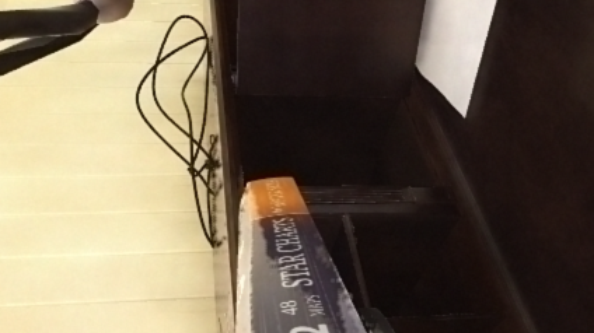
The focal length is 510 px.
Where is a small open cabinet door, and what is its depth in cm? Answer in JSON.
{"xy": [331, 4], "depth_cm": 59.5}
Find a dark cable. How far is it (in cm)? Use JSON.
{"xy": [192, 169], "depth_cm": 64.7}
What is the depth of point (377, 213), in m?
0.528
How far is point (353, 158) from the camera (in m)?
0.758
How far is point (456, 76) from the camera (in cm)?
55.2
